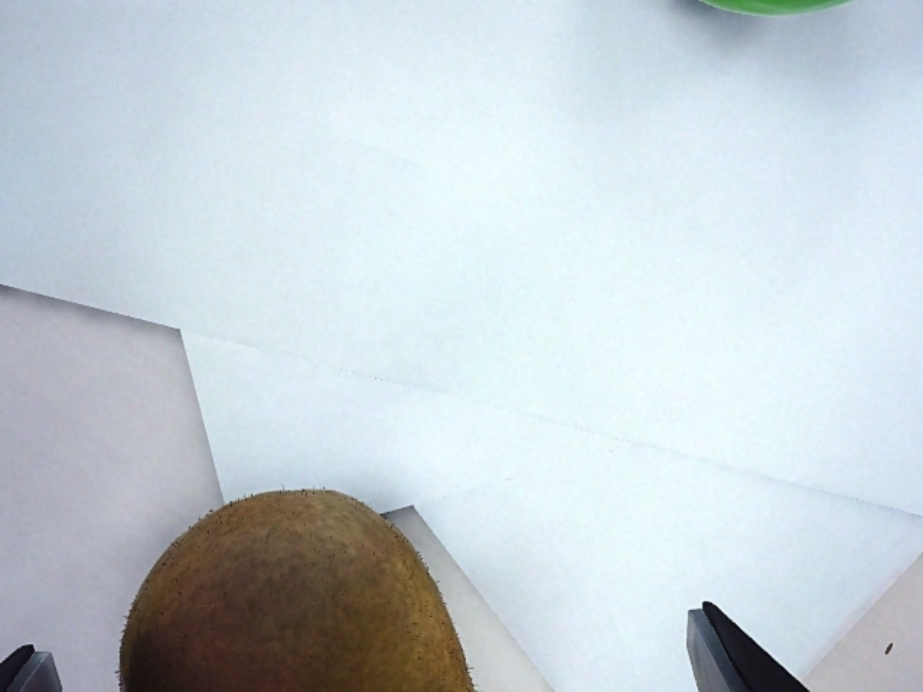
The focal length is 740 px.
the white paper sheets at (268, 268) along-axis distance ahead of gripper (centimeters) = 8
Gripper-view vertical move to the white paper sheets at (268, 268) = up
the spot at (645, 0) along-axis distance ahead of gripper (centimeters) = 12
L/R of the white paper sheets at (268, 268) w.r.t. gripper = left
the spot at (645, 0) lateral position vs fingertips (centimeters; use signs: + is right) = 7
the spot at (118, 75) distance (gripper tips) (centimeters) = 13
